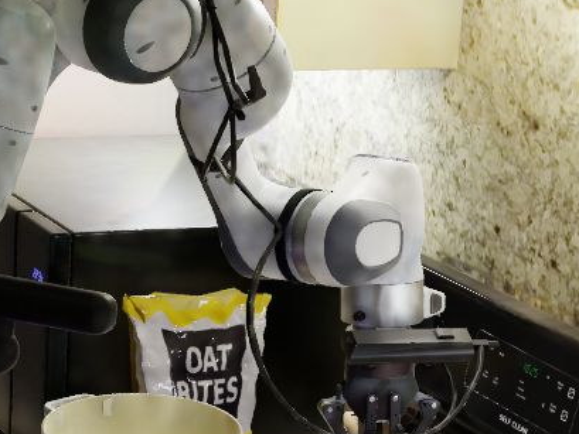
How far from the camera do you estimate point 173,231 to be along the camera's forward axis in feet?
8.766

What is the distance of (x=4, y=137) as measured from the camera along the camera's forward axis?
1.688 meters

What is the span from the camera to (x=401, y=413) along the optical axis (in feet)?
6.940

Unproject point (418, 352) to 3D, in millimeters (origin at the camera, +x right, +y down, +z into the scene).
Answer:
(131, 139, 2014)

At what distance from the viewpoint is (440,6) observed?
2.624m

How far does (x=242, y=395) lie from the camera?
2.691 meters

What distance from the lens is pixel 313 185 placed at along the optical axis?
303.1 centimetres

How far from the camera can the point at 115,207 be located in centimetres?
276.7

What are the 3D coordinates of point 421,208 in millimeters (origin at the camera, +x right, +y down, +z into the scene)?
(138, -9, 2070)

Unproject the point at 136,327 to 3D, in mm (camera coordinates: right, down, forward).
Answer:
(-202, 146, 2611)

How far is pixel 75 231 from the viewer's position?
2.616 m

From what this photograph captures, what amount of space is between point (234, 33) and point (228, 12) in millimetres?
20

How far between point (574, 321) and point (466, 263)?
9.89 inches

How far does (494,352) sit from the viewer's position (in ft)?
7.916
